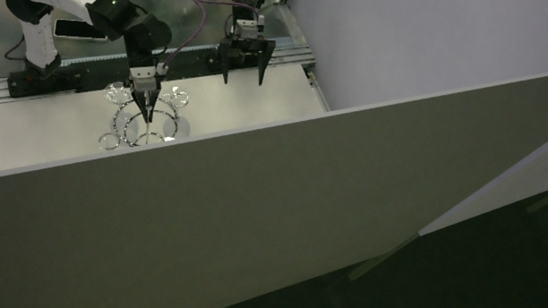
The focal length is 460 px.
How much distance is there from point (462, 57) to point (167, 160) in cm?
86.8

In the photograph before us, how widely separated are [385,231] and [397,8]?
0.61 meters

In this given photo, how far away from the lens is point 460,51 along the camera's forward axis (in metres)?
1.06

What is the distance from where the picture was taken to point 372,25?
137.5cm

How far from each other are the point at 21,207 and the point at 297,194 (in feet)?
1.14

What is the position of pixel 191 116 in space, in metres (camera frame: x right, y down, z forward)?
(-0.268, -0.120, 1.500)

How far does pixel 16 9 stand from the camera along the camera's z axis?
1092mm

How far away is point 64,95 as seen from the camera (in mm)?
1440

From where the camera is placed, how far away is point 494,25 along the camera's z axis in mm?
960

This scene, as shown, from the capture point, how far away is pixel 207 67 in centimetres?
161.5

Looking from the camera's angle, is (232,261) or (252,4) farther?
(252,4)

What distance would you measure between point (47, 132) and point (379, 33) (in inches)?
40.15

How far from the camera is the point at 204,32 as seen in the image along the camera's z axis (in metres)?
1.69

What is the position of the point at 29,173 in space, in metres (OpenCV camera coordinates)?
(-0.191, 0.015, 0.367)

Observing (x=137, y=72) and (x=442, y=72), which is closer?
(x=137, y=72)

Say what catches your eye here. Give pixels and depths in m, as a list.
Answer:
- wine glass rack (148, 106): 1.062 m

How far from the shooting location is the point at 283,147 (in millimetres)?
486

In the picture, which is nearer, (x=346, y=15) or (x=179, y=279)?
(x=179, y=279)
